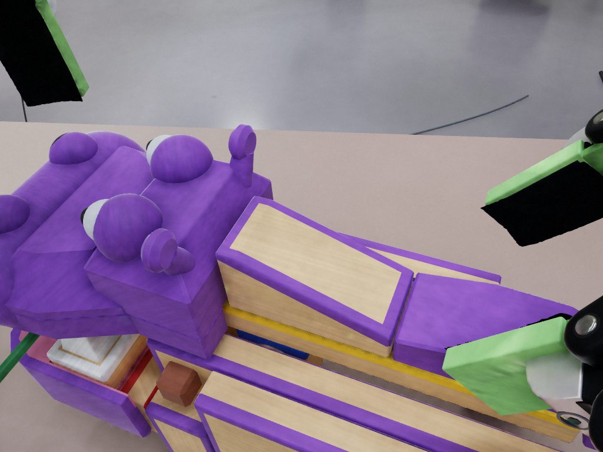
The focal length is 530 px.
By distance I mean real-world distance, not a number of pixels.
Prompt: Can you measure pixel (x=404, y=108) to pixel (x=251, y=280)?
Response: About 185.2 cm

Prompt: Can you measure pixel (x=245, y=180) to pixel (x=163, y=405)?
Response: About 10.5 cm

Prompt: Can you measure pixel (x=512, y=126) to pixel (x=424, y=296)?
Response: About 181.8 cm

Prompt: how much deeper in the frame is pixel (x=512, y=126) than pixel (x=163, y=405)
Response: About 160.3 cm

Prompt: distance from camera to pixel (x=245, y=180)?
Response: About 20.7 cm

Prompt: Which is nearer in depth, pixel (x=424, y=296) or pixel (x=404, y=108)?
Response: Pixel (x=424, y=296)

Prompt: How far does the camera sit from pixel (x=251, y=280)?
Response: About 18.5 cm

Prompt: Estimate how far from the lens pixel (x=525, y=262) is.
Response: About 35.2 cm

